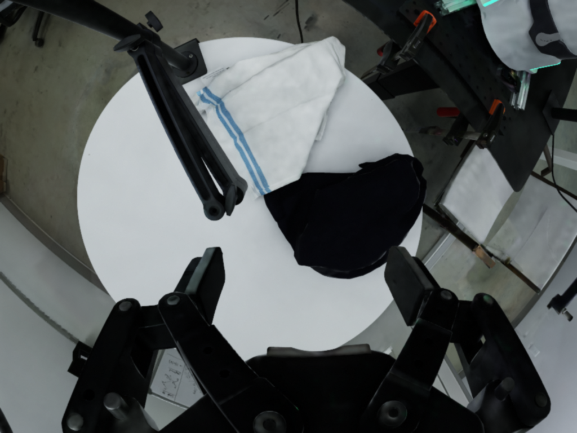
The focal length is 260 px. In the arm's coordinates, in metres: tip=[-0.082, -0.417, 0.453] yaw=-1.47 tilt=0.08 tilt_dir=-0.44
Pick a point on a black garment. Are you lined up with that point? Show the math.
Black garment: pixel (347, 242)
Going straight down, the gripper lands at: (285, 158)
Offset right in the image ≈ 0.117 m
Offset up in the image ≈ -0.152 m
Image right, in the arm's axes = (cos(yaw), sin(yaw)) = (cos(-1.47), sin(-1.47)) = (0.101, -0.995)
Image up, in the arm's axes = (-sin(yaw), cos(yaw)) = (0.995, 0.101)
Move = offset right × image right + offset up × image up = 0.117 × (0.101, -0.995) + (-0.152) × (0.995, 0.101) = (-0.139, -0.132) m
New position = tip + move = (-0.082, -0.417) + (-0.139, -0.132) = (-0.221, -0.549) m
Distance to move = √((-0.139)² + (-0.132)²) = 0.192 m
Lined up (within 0.02 m)? 0.192 ≥ 0.02, so no
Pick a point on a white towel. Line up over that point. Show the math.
White towel: pixel (271, 111)
Going straight down, the gripper lands at: (285, 158)
Offset right in the image ≈ -0.025 m
Offset up in the image ≈ 0.089 m
Image right, in the arm's axes = (cos(yaw), sin(yaw)) = (cos(-1.47), sin(-1.47)) = (0.101, -0.995)
Image up, in the arm's axes = (-sin(yaw), cos(yaw)) = (0.995, 0.101)
Move = offset right × image right + offset up × image up = -0.025 × (0.101, -0.995) + 0.089 × (0.995, 0.101) = (0.086, 0.034) m
New position = tip + move = (-0.082, -0.417) + (0.086, 0.034) = (0.004, -0.383) m
Distance to move = √(0.086² + 0.034²) = 0.092 m
Lined up already (within 0.02 m)? 0.092 ≥ 0.02, so no
